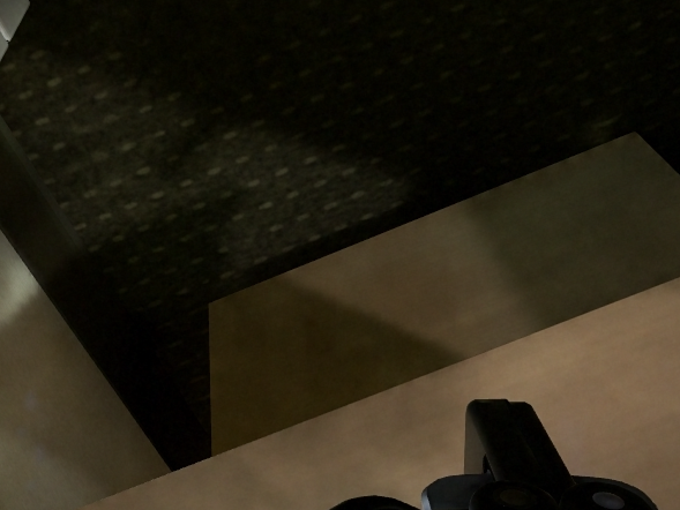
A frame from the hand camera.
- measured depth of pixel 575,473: 8.7 in
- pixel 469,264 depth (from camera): 26.8 in
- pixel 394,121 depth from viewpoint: 31.3 in
